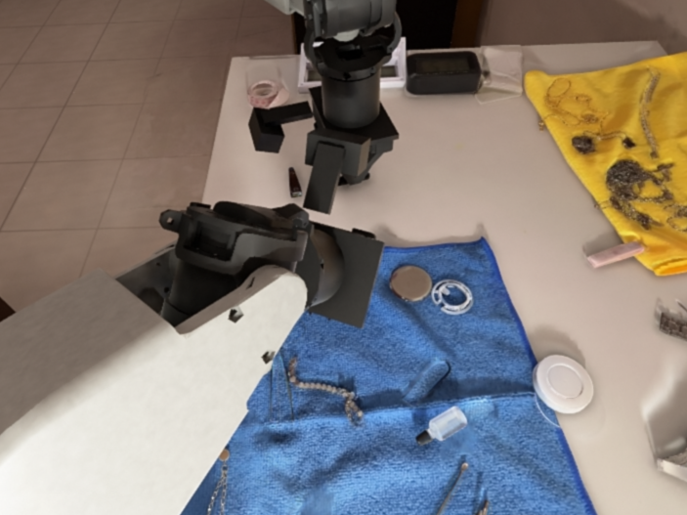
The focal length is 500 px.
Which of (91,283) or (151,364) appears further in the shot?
(91,283)

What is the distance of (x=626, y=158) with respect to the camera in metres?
0.596

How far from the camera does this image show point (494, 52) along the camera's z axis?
2.418ft

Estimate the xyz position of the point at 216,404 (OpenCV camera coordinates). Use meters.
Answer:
(-0.055, 0.063, 0.220)

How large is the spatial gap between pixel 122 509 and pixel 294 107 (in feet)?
1.249

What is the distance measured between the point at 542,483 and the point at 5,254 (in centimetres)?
174.2

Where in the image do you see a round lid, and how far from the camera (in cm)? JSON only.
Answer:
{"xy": [575, 388], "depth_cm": 43.4}

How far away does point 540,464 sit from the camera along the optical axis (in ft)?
1.336

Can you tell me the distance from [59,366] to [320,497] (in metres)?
0.264

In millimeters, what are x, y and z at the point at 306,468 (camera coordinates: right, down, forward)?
(-30, 165, 406)

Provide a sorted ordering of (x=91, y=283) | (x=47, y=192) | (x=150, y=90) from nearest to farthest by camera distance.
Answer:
(x=91, y=283) → (x=47, y=192) → (x=150, y=90)

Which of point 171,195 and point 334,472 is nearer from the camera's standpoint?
point 334,472

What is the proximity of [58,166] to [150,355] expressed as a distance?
1959mm

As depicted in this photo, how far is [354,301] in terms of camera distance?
0.370 meters

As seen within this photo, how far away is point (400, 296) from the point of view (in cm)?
49.2

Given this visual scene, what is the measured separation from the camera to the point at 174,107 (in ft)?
6.651

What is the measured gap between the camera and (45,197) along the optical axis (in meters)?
1.745

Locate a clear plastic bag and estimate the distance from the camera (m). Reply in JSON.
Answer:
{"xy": [503, 84], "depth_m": 0.684}

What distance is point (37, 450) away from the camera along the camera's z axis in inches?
6.82
